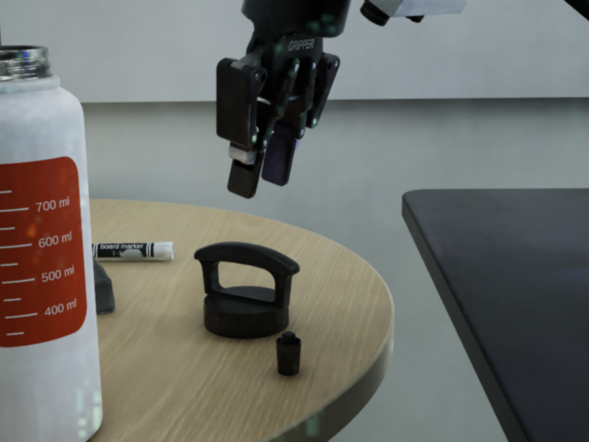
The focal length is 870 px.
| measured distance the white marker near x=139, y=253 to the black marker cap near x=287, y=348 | 31.0 cm |
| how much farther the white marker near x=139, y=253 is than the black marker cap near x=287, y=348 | 26.5 cm |
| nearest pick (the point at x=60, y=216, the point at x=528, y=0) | the point at x=60, y=216 |
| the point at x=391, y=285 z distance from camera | 121.2 cm |
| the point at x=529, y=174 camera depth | 117.6 cm |
